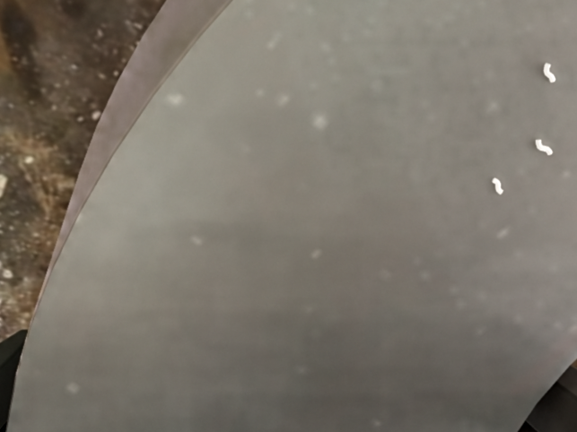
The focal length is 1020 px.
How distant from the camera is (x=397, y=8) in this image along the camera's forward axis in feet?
0.392

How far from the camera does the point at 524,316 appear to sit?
0.141 m

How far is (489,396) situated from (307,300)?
31 mm

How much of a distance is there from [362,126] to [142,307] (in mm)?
39

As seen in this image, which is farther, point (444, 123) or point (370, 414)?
point (370, 414)

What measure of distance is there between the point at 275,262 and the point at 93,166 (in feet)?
0.095

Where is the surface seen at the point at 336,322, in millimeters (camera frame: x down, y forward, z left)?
(14, 140, -7)

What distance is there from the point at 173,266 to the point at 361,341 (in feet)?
0.092

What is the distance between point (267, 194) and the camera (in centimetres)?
13.0

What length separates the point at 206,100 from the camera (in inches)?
4.87

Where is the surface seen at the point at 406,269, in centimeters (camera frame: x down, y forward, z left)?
(0.7, 13.6, -1.6)

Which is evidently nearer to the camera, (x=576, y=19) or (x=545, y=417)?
(x=576, y=19)

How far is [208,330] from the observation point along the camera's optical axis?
5.48 inches

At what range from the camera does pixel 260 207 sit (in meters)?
0.131

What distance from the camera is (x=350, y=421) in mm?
148

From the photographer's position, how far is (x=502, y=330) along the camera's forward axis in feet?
0.464

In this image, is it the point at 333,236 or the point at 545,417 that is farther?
the point at 545,417

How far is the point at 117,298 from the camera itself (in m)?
0.136

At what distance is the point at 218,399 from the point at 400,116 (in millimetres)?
49

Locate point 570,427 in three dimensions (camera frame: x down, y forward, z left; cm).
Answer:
(2.9, 14.4, -3.9)

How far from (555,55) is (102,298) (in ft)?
0.216
